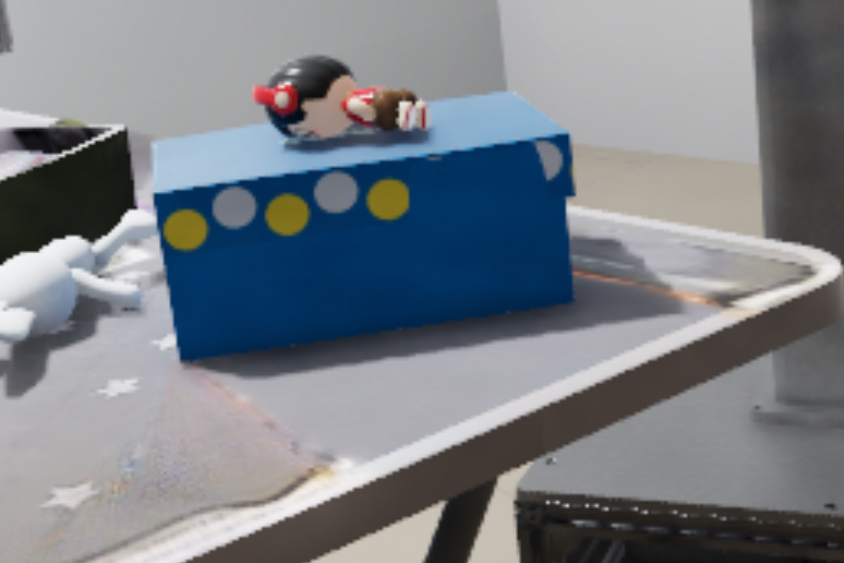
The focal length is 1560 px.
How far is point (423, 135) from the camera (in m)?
0.857
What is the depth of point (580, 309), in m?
0.828
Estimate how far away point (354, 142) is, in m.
0.864
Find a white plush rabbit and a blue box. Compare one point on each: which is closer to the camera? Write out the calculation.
White plush rabbit: at (60, 270), depth ≈ 91.8 cm
Blue box: at (276, 276), depth ≈ 82.6 cm
Depths: 82.6 < 91.8
Closer: blue box
